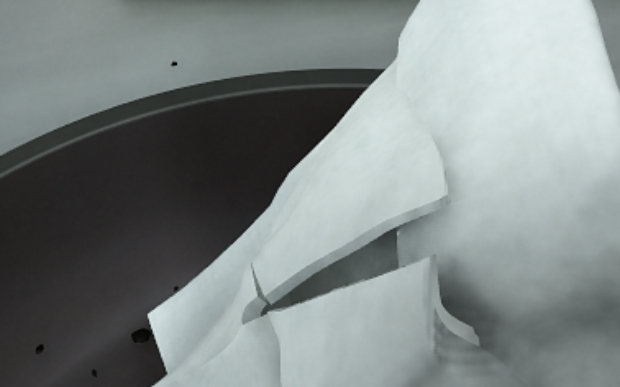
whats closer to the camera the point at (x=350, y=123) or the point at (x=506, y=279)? It's the point at (x=506, y=279).
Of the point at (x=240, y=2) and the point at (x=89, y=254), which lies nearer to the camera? Going with the point at (x=89, y=254).
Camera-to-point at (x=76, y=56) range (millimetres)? Roughly 345 mm.
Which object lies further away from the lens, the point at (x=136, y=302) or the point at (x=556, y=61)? The point at (x=136, y=302) is further away.
